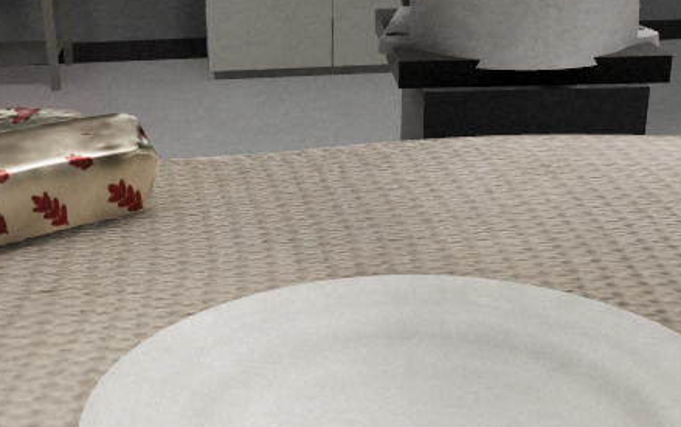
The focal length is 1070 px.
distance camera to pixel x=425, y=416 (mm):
298
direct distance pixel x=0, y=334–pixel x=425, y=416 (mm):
149
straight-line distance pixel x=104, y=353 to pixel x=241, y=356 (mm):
48
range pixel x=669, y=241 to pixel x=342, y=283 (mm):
146
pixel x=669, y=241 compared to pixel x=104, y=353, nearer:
pixel x=104, y=353
